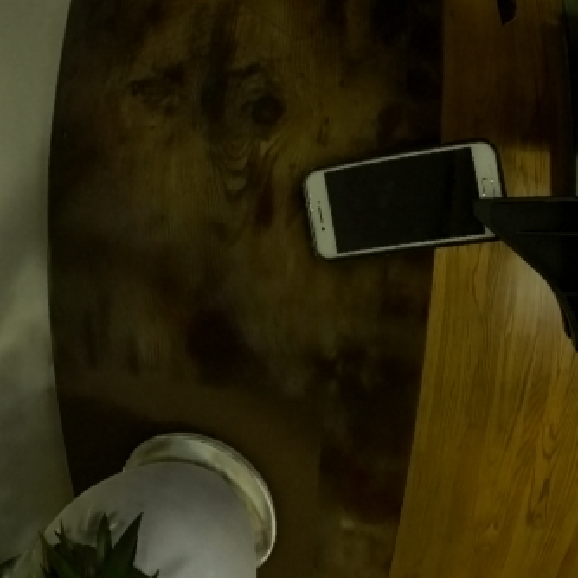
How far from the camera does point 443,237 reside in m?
0.293

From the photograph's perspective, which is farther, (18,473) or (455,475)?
(455,475)

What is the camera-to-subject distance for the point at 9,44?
0.328 metres

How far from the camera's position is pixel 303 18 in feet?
1.043

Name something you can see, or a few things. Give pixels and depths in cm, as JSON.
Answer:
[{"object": "white smartphone", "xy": [374, 187], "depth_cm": 30.6}]

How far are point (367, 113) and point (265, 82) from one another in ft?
0.275

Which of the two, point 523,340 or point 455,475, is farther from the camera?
point 455,475

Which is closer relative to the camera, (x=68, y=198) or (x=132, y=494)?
(x=132, y=494)

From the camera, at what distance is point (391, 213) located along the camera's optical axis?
305 millimetres

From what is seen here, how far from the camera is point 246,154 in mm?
343

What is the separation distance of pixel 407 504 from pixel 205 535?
1.066 m

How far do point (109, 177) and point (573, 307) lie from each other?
379 millimetres

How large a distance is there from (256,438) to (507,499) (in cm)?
105.9

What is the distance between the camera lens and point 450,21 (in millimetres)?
957

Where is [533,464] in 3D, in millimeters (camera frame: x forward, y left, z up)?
(1047, -670, -473)

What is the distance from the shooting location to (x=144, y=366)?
0.388 m

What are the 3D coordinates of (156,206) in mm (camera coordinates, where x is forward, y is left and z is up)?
(365, 111, 70)

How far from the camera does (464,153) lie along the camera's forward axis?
278mm
